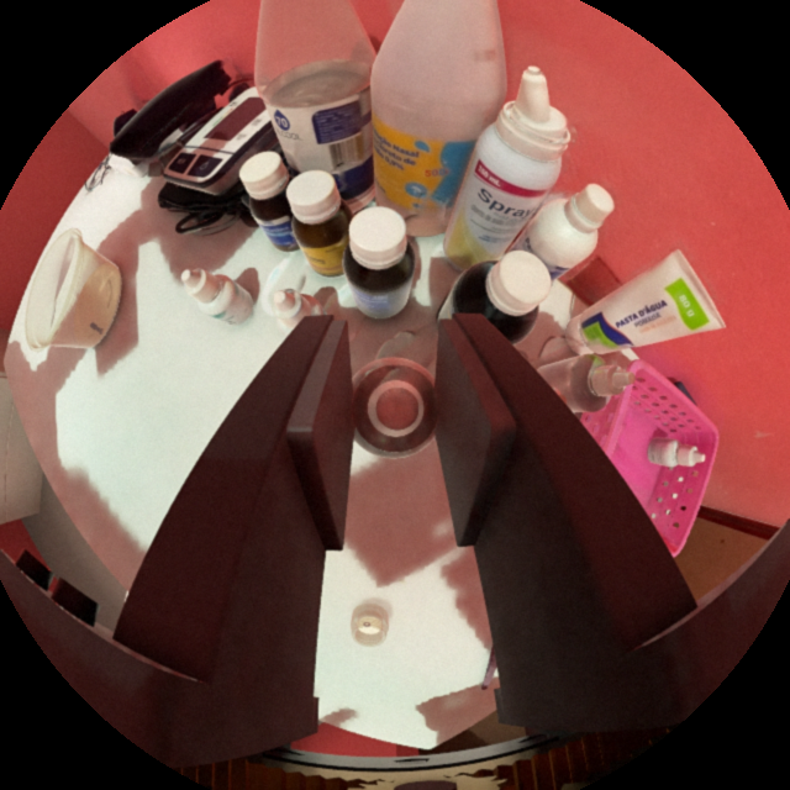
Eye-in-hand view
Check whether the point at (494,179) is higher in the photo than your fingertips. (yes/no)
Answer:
Yes.
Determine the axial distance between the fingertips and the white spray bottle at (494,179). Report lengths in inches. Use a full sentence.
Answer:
The forward distance from the fingertips along the tool axis to the white spray bottle at (494,179) is 3.5 inches.
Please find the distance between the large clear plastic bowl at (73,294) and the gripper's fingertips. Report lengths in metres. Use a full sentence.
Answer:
The large clear plastic bowl at (73,294) is located 0.291 metres from the end effector's fingertips.
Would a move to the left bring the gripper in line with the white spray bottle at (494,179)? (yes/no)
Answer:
No.
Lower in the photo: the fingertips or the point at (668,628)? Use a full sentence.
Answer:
In the photo, the point at (668,628) appears lower than the fingertips.
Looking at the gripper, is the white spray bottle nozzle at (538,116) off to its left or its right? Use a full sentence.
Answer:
The lateral correction needed for the white spray bottle nozzle at (538,116) is to the right.
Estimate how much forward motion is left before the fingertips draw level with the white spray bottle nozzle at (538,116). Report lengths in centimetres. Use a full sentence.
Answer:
In the gripper's forward direction, the gap from the tips to the white spray bottle nozzle at (538,116) measures 6.3 centimetres.
